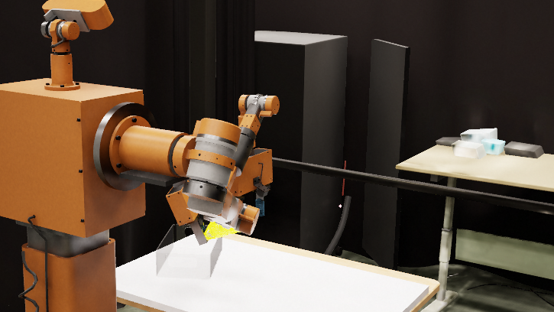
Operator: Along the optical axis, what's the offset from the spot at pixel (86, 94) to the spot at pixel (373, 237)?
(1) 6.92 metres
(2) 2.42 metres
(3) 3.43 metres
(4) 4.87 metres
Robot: 2
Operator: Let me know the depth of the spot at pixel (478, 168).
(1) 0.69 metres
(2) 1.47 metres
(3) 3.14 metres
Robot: 3
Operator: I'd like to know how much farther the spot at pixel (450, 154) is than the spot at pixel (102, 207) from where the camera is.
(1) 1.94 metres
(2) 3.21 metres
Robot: 1
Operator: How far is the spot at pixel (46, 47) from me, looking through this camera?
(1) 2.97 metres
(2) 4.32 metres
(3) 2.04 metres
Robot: 1
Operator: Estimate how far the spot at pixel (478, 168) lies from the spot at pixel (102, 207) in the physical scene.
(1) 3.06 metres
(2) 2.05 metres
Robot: 2
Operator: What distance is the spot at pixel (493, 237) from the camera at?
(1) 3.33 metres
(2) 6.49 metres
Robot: 1
